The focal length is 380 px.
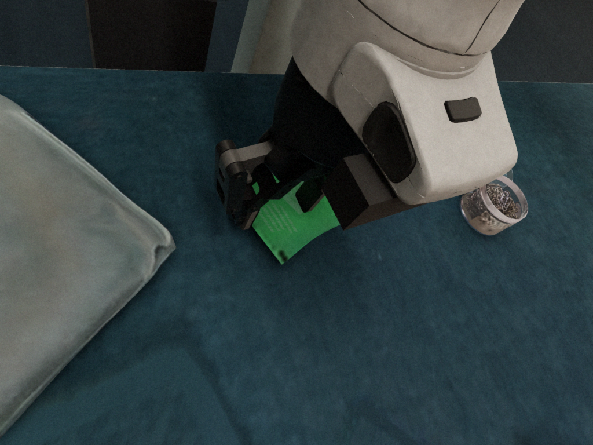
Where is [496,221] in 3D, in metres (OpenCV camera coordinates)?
(0.215, -0.001, 0.412)

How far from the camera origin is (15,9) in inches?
48.79

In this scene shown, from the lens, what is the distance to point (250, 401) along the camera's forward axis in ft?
0.90

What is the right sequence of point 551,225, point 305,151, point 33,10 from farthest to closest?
point 33,10 > point 551,225 > point 305,151

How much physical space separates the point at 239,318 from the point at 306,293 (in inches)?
2.46

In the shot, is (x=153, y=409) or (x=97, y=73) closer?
(x=153, y=409)

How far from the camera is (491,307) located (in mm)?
392

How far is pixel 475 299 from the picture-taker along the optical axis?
1.277 feet

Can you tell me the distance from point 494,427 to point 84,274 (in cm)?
35.4

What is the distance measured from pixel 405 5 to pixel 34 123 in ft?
0.97

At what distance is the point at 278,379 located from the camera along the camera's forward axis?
288 millimetres

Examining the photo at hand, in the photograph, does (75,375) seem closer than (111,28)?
Yes

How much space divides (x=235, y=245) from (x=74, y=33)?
1347 millimetres

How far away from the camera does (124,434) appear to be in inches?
9.48

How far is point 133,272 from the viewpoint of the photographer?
0.885ft

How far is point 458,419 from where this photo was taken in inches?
12.74

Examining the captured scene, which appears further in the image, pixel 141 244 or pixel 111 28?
pixel 111 28

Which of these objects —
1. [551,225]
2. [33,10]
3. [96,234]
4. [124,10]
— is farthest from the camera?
[33,10]

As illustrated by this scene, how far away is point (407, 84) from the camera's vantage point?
0.498 ft

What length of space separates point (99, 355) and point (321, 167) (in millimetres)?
198

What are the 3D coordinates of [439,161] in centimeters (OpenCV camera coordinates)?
(5.7, -2.4, 15.2)

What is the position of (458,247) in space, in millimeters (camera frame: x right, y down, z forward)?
(176, 27, 414)

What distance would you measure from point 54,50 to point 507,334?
4.774 feet
